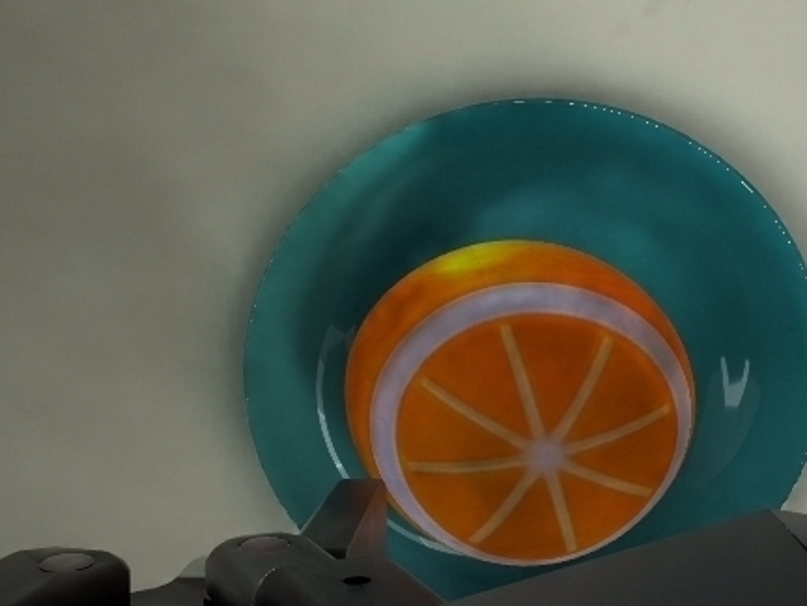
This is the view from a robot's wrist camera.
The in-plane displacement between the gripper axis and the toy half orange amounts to 0.5 cm to the left and 1.2 cm up.
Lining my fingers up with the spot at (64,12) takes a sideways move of 9.3 cm to the left.
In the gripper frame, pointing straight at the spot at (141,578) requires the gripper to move down.
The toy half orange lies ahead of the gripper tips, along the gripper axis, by 0.9 cm.
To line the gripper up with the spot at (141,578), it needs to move 8.8 cm to the left.
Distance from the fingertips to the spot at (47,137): 12.4 cm.
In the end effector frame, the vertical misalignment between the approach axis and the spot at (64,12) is 8.3 cm up.
